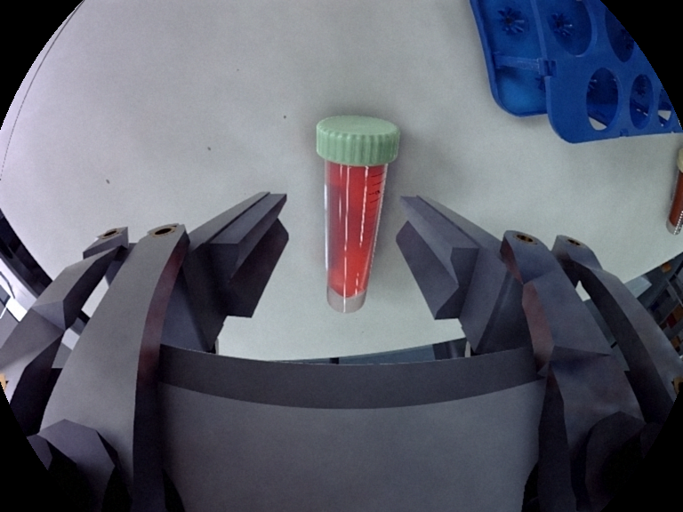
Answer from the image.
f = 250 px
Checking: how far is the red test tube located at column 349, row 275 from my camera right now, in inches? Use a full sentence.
The photo places the red test tube located at column 349, row 275 at a depth of 5.4 in.
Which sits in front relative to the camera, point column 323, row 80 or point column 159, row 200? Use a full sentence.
Weighing point column 323, row 80 against point column 159, row 200 for camera distance, the nearer is point column 323, row 80.
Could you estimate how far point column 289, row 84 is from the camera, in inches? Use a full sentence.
Relative to the camera, point column 289, row 84 sits at a depth of 3.7 in.
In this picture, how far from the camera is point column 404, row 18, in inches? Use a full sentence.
The distance between the lens and point column 404, row 18 is 2.8 in.
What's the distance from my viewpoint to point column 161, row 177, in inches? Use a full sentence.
The distance from the camera to point column 161, row 177 is 4.8 in.
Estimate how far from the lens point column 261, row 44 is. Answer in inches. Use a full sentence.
Point column 261, row 44 has a depth from the camera of 3.1 in.
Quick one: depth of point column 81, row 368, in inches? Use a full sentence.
Looking through the camera, point column 81, row 368 is about 0.5 in away.
